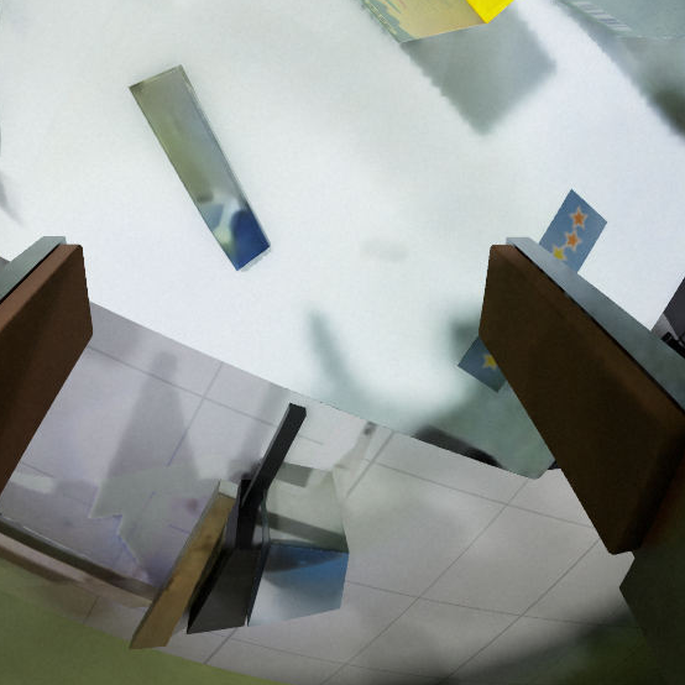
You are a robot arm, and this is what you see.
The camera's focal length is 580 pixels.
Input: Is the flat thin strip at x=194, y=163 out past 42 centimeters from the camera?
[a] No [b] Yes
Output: a
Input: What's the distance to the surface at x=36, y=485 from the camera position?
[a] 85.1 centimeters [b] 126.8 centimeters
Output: b
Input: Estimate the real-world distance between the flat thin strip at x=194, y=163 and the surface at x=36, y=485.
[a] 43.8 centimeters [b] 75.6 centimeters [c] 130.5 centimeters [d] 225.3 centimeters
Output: c
